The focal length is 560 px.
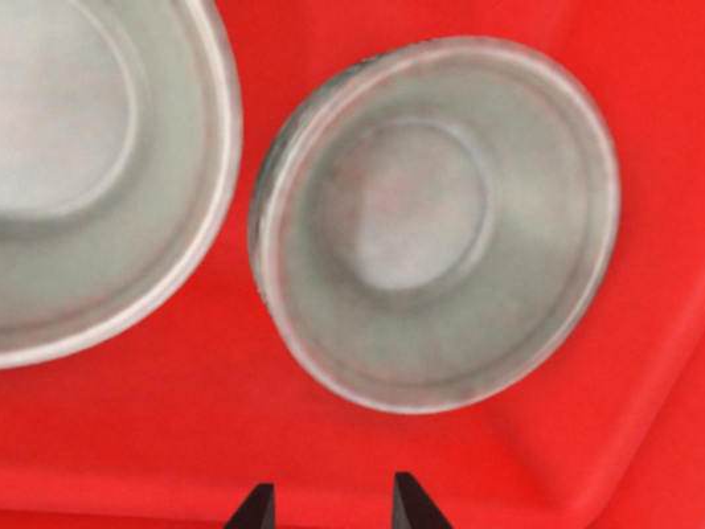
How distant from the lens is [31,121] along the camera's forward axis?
19.5cm

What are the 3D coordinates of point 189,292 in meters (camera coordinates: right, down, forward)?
(-0.076, 0.013, 0.264)

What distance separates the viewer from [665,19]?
0.778 ft

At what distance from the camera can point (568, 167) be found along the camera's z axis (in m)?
0.233

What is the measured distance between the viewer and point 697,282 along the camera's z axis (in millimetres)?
209

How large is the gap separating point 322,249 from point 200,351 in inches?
2.69

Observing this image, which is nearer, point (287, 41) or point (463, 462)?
point (463, 462)

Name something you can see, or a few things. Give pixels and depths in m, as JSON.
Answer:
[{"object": "small metal bowl", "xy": [426, 250], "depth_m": 0.270}]

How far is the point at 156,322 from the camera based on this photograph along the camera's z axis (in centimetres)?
23.5

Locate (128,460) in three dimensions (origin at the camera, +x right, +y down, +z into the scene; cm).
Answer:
(-6.7, 5.9, 17.0)

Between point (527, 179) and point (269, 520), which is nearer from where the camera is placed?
point (269, 520)

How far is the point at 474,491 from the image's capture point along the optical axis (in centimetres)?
22.1

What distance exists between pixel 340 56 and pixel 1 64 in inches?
5.44

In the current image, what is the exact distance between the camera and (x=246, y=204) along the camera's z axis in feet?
0.904

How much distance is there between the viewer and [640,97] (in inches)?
9.47

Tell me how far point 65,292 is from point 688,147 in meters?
0.234

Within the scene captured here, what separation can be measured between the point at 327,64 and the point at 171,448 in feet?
0.590

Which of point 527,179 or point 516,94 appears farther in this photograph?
point 527,179
